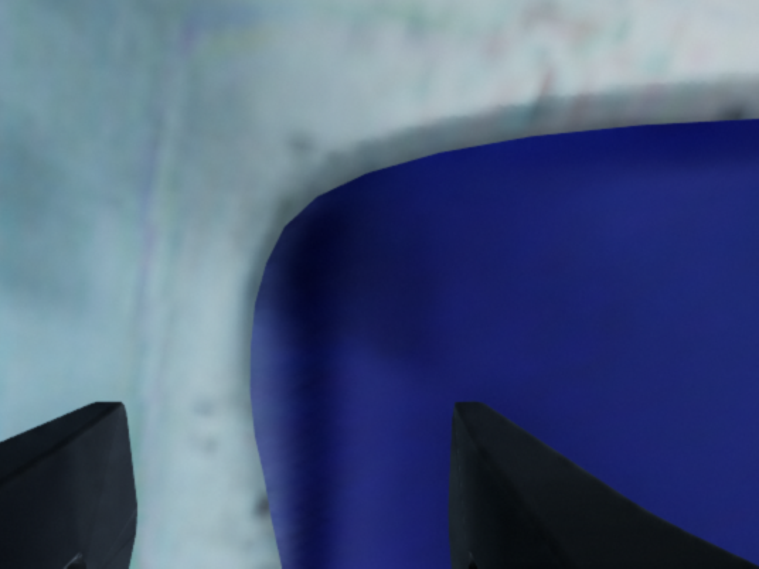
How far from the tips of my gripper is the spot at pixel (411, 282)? about 2.2 cm
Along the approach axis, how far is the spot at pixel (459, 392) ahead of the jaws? about 1.2 cm
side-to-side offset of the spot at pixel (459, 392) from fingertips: right by 1.7 cm
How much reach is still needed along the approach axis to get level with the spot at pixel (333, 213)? about 1.4 cm
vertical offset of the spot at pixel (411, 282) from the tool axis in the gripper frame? up by 1.3 cm
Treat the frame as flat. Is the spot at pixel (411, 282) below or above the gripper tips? above
